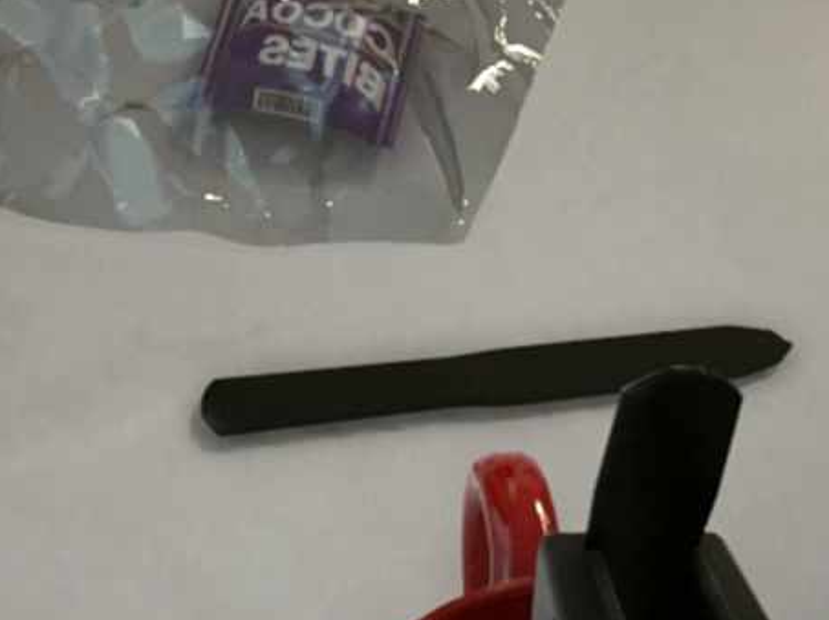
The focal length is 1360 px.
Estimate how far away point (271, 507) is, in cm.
34.3
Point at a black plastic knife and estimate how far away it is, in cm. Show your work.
Position in the image: (542, 363)
Edge pixels: (199, 409), (791, 347)
Span in pixels = √((791 − 199)² + (409 − 347)²) = 595 px
Physical span ≈ 15.6 cm
Depth = focal length × physical span ÷ span in pixels = 1360 × 15.6 ÷ 595 = 35.7 cm
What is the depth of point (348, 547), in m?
0.340
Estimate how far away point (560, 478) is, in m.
0.348
